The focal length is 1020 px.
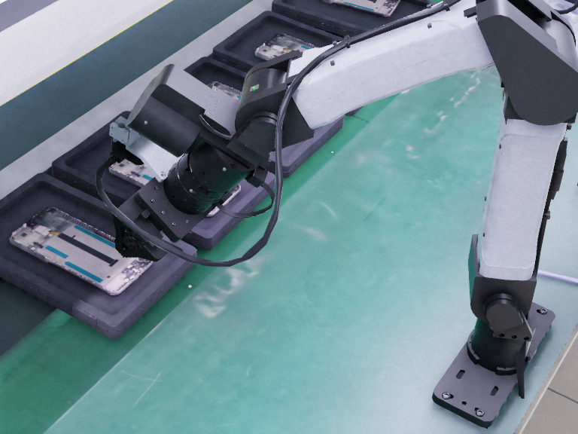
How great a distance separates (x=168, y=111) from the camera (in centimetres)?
95.7

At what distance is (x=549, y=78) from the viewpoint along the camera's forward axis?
0.86m

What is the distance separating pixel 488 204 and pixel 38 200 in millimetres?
589

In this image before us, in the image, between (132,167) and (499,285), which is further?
(132,167)

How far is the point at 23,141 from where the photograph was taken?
4.616 feet

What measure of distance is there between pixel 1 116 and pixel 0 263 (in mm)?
331

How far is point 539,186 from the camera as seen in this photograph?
96.5 cm

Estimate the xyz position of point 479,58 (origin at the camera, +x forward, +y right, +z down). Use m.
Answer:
(0.876, 0.163, -0.135)

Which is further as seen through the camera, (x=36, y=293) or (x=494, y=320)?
(x=36, y=293)

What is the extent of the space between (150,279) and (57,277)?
4.21 inches

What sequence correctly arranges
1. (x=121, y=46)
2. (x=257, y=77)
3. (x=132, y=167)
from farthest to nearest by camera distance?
(x=121, y=46) > (x=132, y=167) > (x=257, y=77)

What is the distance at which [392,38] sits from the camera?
89.4 centimetres

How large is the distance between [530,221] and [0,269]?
606 millimetres

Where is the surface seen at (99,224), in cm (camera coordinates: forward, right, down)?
(127.0, -23.5, 0.9)

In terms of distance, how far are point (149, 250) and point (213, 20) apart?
74.6 centimetres

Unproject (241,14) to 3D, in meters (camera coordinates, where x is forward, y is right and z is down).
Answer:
(1.715, -0.080, -0.338)

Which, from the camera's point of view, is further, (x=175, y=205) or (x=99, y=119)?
(x=99, y=119)

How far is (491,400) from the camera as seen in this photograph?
1092mm

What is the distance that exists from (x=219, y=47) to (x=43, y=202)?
436 mm

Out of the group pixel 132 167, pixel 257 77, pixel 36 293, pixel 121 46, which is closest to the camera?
pixel 257 77

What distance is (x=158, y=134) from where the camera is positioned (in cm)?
96.6

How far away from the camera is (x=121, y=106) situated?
1484mm

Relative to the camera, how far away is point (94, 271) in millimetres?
1200
